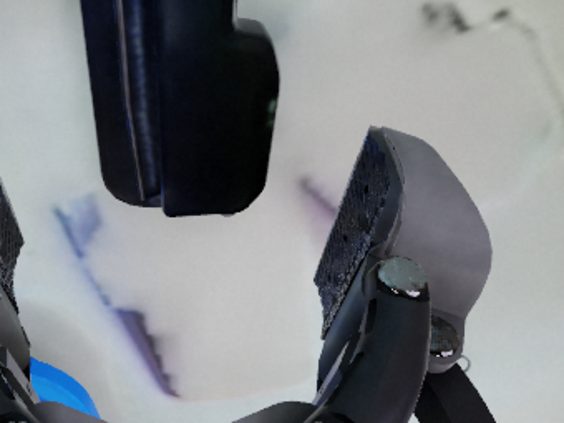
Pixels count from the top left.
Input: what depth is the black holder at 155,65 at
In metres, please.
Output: about 0.137 metres
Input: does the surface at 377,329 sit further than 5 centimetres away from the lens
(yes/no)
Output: yes
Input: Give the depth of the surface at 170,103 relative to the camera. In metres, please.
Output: about 0.139 metres
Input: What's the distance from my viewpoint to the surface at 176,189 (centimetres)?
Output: about 15.9 centimetres
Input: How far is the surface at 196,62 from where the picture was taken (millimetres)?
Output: about 132 millimetres
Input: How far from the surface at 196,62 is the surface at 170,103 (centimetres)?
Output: about 1.6 centimetres
